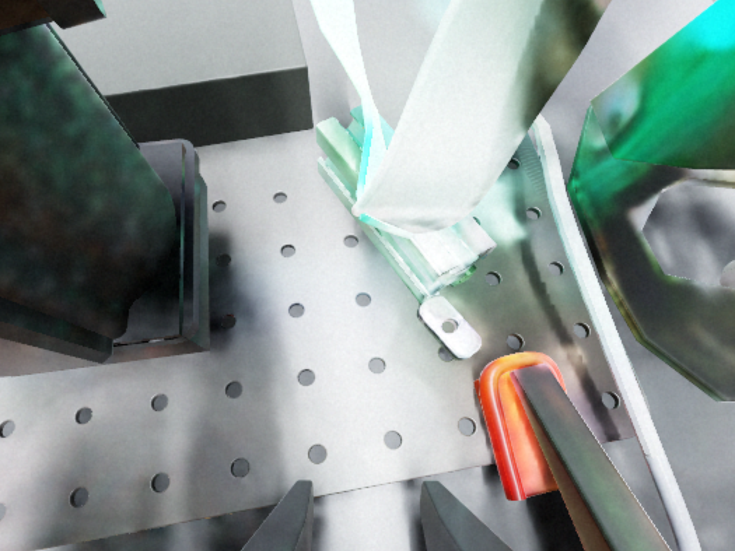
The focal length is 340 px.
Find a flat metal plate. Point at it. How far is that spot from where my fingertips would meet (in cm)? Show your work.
Where the fingertips would meet: pixel (366, 490), depth ~ 8.7 cm
Flat metal plate: pixel (464, 336), depth ~ 11.9 cm
Ahead = object depth - fingertip depth = 11.9 - 8.7 = 3.2 cm
Right of the fingertips ~ 3.6 cm
Down from the fingertips ~ -3.7 cm
Total distance = sqrt(ahead**2 + right**2 + down**2) = sqrt(3.2**2 + 3.6**2 + (-3.7)**2) = 6.1 cm
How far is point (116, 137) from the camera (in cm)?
7.1
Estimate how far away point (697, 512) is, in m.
0.118
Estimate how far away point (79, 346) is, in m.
0.072
